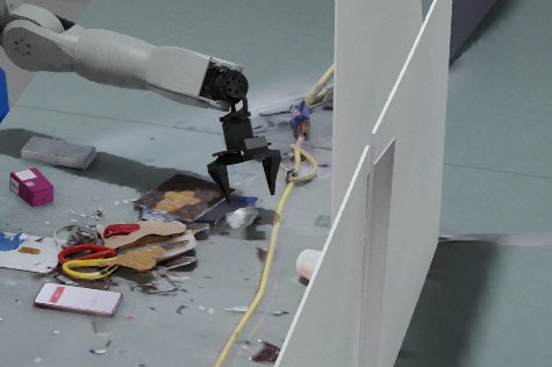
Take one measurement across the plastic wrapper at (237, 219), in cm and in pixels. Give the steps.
Actual span ≈ 9.1 cm
Endpoints: (214, 227), (257, 213)
Span in pixels = √((257 - 214)² + (227 - 213)²) = 45 px
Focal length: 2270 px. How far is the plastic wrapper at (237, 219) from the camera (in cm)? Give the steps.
Distance = focal length · actual span / span in pixels = 2270 · 9.1 / 45 = 459.0 cm
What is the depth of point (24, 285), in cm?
422.6
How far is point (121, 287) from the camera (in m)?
4.241
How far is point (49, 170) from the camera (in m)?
4.628
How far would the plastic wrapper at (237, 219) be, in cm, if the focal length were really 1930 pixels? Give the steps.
Distance = focal length · actual span / span in pixels = 1930 · 9.1 / 45 = 390.3 cm
